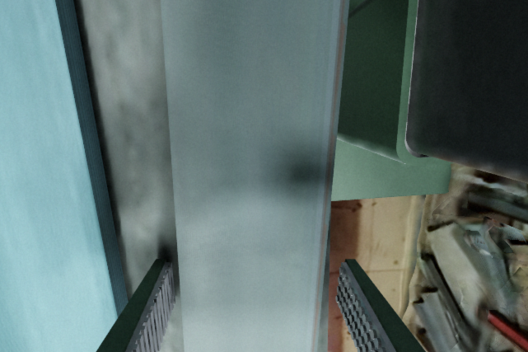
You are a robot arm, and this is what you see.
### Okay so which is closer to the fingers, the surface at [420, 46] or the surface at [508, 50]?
surface at [508, 50]

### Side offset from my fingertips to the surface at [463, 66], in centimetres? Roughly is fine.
12 right

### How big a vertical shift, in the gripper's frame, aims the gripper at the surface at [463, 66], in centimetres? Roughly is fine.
10 up

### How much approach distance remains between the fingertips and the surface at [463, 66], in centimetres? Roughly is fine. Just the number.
7

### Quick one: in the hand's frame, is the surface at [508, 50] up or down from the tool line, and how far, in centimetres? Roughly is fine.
10 up

